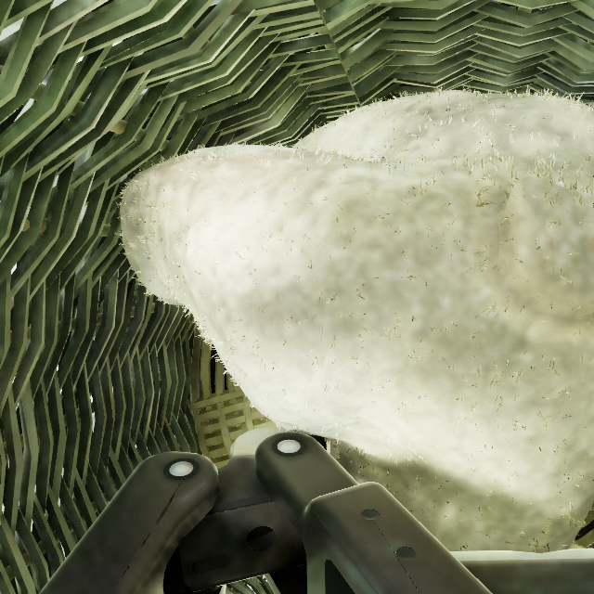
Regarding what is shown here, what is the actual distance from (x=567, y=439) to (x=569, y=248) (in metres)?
0.033

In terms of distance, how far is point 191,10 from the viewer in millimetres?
111

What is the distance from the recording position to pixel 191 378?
23.8cm

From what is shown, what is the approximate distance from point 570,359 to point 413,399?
2.5 centimetres

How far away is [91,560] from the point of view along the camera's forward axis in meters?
0.088

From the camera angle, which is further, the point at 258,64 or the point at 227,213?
the point at 258,64

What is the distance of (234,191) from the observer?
116 mm

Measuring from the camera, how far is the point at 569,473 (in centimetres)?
11.2

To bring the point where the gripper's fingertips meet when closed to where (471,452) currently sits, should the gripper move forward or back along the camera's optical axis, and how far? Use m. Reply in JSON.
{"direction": "back", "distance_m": 0.055}

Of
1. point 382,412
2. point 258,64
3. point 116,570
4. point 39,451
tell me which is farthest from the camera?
point 39,451

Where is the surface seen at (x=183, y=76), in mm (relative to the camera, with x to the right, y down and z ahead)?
(-22, -44, 130)

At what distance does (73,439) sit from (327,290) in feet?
0.333

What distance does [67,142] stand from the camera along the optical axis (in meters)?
0.120

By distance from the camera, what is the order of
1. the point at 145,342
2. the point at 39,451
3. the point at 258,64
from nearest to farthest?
the point at 258,64 → the point at 39,451 → the point at 145,342

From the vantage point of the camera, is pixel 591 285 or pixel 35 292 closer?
pixel 591 285

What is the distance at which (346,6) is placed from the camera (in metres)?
0.131

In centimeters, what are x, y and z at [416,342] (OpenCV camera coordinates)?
(1.9, 0.7, 10.3)

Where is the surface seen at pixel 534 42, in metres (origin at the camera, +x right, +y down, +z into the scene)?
(0.057, -0.061, 0.159)

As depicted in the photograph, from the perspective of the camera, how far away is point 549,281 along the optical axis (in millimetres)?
98

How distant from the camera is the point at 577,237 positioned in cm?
9.6

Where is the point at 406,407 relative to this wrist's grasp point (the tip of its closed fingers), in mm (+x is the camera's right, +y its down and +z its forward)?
(-17, -5, -57)

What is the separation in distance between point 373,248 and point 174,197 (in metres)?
0.043

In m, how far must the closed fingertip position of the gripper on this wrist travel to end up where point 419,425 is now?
0.056

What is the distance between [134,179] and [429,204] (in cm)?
6.9

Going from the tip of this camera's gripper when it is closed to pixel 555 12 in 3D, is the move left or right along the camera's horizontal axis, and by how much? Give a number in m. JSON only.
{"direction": "right", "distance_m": 0.022}

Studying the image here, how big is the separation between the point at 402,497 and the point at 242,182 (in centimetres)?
6.5

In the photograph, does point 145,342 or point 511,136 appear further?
point 145,342
